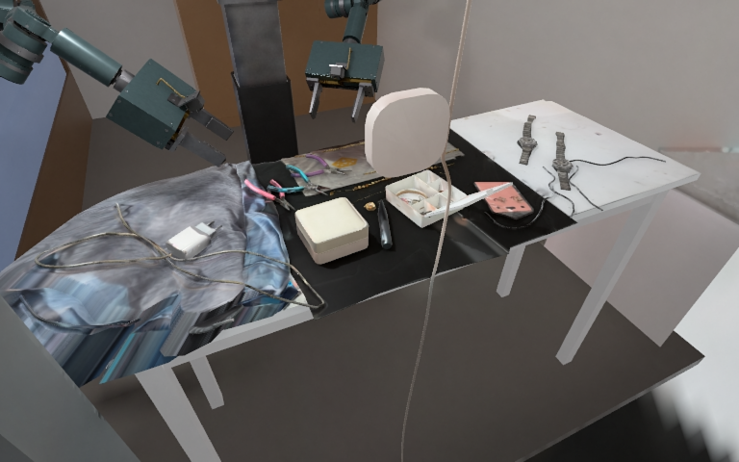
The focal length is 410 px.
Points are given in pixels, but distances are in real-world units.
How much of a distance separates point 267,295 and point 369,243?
203 millimetres

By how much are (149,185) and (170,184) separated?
60mm

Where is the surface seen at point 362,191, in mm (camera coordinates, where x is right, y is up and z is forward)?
(-15, 80, 834)

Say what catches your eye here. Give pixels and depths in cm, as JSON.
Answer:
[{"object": "streaky blue-grey cloth", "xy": [145, 344], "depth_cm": 53.2}, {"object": "rumpled grey cloth", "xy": [140, 295], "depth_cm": 54.6}, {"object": "white compartment box", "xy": [418, 182], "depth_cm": 82.2}, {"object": "cream jewellery case", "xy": [322, 230], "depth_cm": 66.2}, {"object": "beige cord", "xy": [111, 261], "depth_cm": 54.1}, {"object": "teal handled pliers", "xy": [310, 184], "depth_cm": 83.1}]

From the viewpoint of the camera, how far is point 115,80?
621 mm

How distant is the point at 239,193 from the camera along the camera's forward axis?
2.514 feet

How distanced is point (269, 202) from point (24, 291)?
0.38 m

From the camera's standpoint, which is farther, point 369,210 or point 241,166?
point 241,166

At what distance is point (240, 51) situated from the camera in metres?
1.01

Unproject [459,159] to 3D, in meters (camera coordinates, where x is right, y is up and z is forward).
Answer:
(0.203, 0.162, 0.935)

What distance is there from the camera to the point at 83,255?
0.54 metres

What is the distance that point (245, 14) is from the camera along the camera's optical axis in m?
0.96

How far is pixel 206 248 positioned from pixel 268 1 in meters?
0.65

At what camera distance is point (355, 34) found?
879mm

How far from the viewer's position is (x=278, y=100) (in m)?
1.10

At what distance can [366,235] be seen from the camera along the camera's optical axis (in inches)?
26.85

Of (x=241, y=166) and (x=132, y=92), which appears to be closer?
(x=132, y=92)

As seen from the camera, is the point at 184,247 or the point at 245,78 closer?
the point at 184,247
